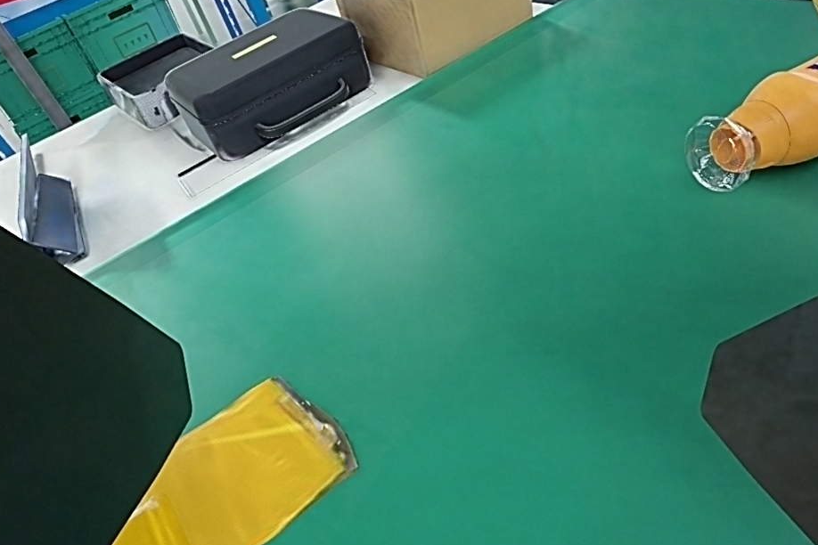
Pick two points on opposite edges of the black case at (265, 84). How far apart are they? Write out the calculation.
True span ≈ 28.3 cm
Edge pixels: (186, 124), (361, 37)
Span in the image = √((361 - 186)² + (124 - 37)²) = 195 px
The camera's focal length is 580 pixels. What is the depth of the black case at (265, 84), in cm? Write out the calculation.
Depth = focal length × true span / span in the image = 580 × 28.3 / 195 = 84.2 cm
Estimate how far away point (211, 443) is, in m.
0.453
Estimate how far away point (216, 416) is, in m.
0.471
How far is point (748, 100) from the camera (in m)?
0.492
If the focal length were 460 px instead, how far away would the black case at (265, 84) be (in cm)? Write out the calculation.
Depth = focal length × true span / span in the image = 460 × 28.3 / 195 = 66.8 cm
